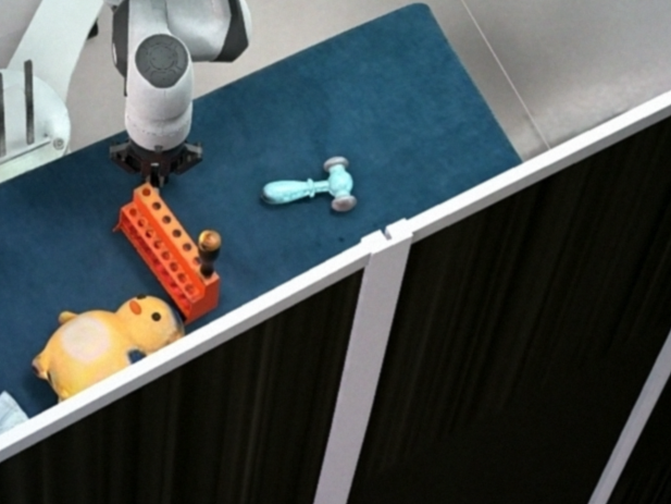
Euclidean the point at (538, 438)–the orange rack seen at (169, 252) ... 0.6 meters
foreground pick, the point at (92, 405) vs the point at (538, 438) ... the point at (92, 405)
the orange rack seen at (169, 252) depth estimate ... 3.9 meters
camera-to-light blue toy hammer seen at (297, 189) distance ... 4.0 meters
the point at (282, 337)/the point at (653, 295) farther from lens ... the point at (653, 295)
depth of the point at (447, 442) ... 3.5 meters
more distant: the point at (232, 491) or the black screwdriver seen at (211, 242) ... the black screwdriver seen at (211, 242)
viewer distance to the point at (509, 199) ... 2.9 meters
